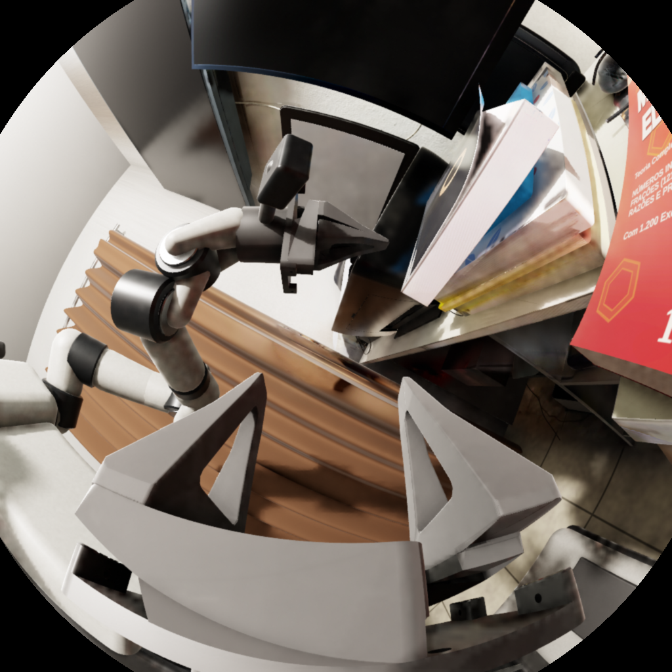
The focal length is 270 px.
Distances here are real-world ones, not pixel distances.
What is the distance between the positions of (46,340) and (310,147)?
5.941 feet

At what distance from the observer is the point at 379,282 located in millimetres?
316

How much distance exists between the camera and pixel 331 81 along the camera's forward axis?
0.201 meters

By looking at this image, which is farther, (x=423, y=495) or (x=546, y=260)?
(x=546, y=260)

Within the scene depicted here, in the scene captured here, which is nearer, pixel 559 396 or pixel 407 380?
pixel 407 380

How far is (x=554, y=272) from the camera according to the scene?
0.143m

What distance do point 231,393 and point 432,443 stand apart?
68mm

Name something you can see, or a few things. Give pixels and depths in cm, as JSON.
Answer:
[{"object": "yellowish notebook", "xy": [476, 293], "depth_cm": 22.1}]

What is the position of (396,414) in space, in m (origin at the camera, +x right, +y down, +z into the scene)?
(0.186, 0.243, 0.798)

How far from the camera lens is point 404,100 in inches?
7.68

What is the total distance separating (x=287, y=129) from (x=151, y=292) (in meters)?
0.420

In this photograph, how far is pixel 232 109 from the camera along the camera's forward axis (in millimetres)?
505

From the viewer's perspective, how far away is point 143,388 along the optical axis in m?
0.383

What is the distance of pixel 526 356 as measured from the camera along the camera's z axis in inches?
15.09

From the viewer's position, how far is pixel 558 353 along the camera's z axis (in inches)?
15.39

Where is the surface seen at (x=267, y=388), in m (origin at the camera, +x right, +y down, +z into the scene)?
(-0.235, 0.181, 0.895)

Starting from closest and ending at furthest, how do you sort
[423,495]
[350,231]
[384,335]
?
[423,495] → [350,231] → [384,335]

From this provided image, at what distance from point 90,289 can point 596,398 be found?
74.54 inches
